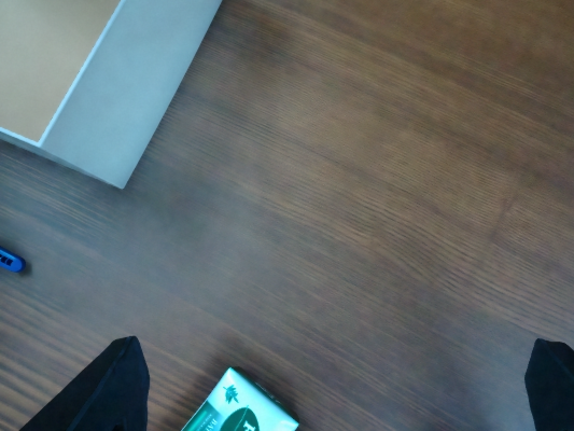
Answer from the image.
Taken left-right from the claw, the spot at pixel (x=444, y=269) is located 71 mm right.
The distance from the fingertips to the spot at pixel (x=325, y=123) is 303 mm.
The spot at pixel (x=154, y=389) lies to the gripper's left.
To be level with the spot at pixel (x=154, y=389), the gripper must still advance 147 mm.
